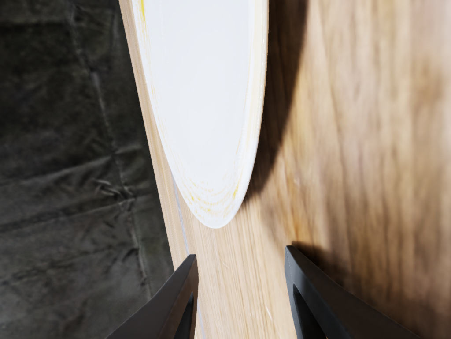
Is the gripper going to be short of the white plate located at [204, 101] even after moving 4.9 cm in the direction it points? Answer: Yes.
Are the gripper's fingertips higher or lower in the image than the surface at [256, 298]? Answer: Higher.
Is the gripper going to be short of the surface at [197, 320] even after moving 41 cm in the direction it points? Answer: No.
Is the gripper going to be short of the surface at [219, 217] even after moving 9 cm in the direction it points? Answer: No.
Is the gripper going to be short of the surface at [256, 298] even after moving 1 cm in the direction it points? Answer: Yes.
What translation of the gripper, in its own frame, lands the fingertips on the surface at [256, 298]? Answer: 1.3 cm to the right / 5.7 cm down / 2.7 cm forward.
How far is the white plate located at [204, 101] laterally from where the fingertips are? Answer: 2.1 cm to the left.
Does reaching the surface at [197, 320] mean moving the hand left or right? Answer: Left.
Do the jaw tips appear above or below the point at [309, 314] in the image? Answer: Above.
